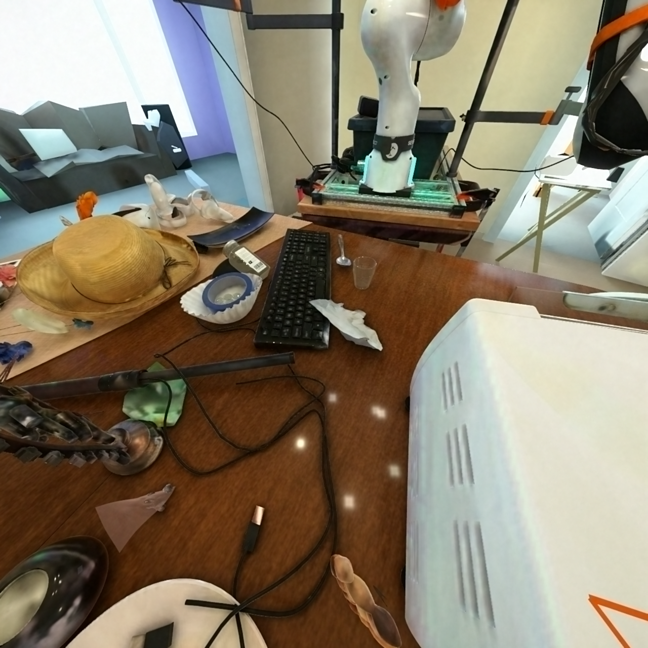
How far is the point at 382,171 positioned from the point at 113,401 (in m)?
0.863

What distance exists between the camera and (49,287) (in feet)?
1.500

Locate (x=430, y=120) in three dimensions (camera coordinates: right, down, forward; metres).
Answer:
(0.345, -0.659, 0.710)

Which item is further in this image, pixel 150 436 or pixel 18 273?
pixel 18 273

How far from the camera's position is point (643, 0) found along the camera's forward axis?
0.235 meters

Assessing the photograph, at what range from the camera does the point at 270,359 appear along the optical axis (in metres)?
0.333

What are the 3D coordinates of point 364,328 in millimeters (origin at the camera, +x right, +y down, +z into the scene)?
(78, 8, 418)

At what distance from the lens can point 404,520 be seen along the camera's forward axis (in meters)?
0.249

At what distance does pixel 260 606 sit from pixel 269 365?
0.793 ft

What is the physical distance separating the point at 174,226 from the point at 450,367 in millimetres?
898

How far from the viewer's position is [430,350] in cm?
24.8

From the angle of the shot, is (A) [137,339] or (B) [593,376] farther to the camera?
(A) [137,339]

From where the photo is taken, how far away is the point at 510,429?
124 millimetres

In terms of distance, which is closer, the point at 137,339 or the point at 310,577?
the point at 310,577

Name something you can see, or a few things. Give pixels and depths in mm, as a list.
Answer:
- clear rectangular container (239, 261): 512 mm
- straw hat (109, 252): 403 mm
- dark openwork ornament (134, 448): 278 mm
- brown braided ornament (373, 621): 152 mm
- white fluted bowl (189, 299): 463 mm
- black keyboard (291, 322): 426 mm

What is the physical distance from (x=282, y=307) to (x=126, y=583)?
391 millimetres

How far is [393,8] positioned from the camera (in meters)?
0.455

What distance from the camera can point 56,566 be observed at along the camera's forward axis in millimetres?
191
